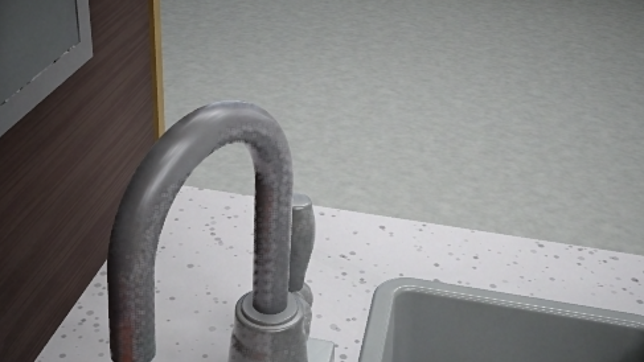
please estimate depth for the surface at (210,353)
[centimetres] Format: JSON
Answer:
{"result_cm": 47.4}
depth of the tap spout seen at (271,282)
[centimetres] Format: JSON
Answer:
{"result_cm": 37.9}
For this image, determine the depth of the surface at (168,305). [centimetres] Format: JSON
Answer:
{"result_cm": 50.7}
how far the tap spout seen at (271,282) from the surface at (345,311)
[centimetres] Format: JSON
Answer:
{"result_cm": 14.2}
